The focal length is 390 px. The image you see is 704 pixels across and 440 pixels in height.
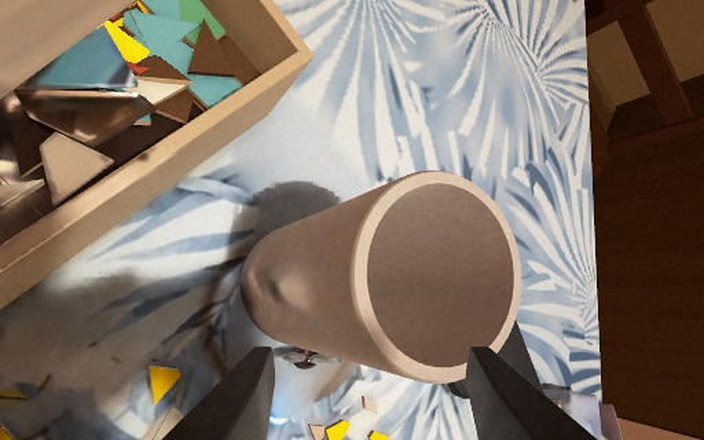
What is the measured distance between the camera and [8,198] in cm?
16.8

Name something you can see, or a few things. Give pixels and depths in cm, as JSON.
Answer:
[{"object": "grey vase", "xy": [377, 255], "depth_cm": 26.7}, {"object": "tile scrap", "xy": [68, 113], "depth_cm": 18.3}, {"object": "wooden box", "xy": [120, 191], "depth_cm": 16.5}, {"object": "yellow triangle", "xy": [158, 384], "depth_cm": 22.7}]

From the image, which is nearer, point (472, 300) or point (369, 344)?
point (369, 344)

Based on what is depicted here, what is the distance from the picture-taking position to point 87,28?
11.3cm

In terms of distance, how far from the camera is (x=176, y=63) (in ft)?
0.711

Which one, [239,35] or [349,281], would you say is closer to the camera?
[349,281]

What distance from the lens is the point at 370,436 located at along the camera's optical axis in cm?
29.1

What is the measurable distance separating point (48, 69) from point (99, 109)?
26 millimetres

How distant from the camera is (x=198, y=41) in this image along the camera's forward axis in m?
0.220

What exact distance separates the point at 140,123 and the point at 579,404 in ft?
1.388

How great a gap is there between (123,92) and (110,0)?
0.294ft

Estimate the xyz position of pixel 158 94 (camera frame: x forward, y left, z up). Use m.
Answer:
(0.209, 0.103, 0.067)

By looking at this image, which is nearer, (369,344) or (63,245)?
(369,344)

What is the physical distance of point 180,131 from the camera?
175 mm

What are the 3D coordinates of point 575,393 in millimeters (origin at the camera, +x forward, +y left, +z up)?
(371, -212, -165)

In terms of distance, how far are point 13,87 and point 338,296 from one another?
115 mm

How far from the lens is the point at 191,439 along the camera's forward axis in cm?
6.1

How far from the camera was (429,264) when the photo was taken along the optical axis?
0.748 ft
